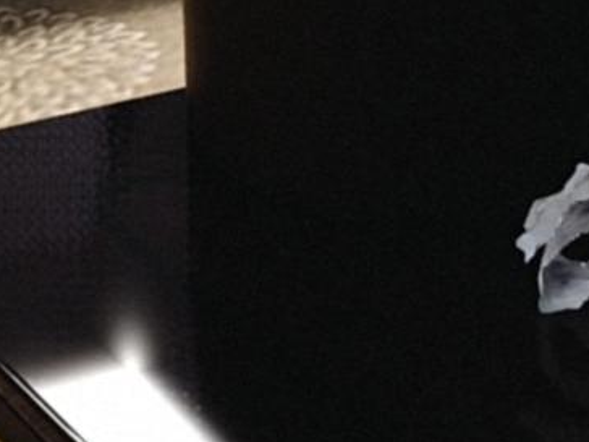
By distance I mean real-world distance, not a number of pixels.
1. Distance, the spot at [377, 2] to the spot at [224, 289]? Answer in a sentence.
The straight-line distance between the spot at [377, 2] and the spot at [224, 289] is 11.3 centimeters.
2. closer one? the spot at [301, 408] / the spot at [334, 206]
Answer in a sentence.
Measured from the camera, the closer of the spot at [301, 408] and the spot at [334, 206] is the spot at [301, 408].
3. please estimate depth for the spot at [377, 2]
Tell me briefly.
The depth at the spot at [377, 2] is 77.1 centimeters.
4. From this vantage point, how far off is the spot at [80, 365]? Answer in a sentence.
The camera sees the spot at [80, 365] at a depth of 71.8 centimeters.
5. If you stretched a string from the spot at [301, 408] straight to the spot at [13, 342], how long would it be? Answer in a sentence.
Measured point to point, the spot at [301, 408] and the spot at [13, 342] are 10.5 centimeters apart.
6. distance from camera to the spot at [224, 289]? Answer in a sentence.
The image puts the spot at [224, 289] at a depth of 76.5 centimeters.
7. Depth to the spot at [2, 203], please. Answer in a sentence.
Relative to the camera, the spot at [2, 203] sits at a depth of 83.0 centimeters.
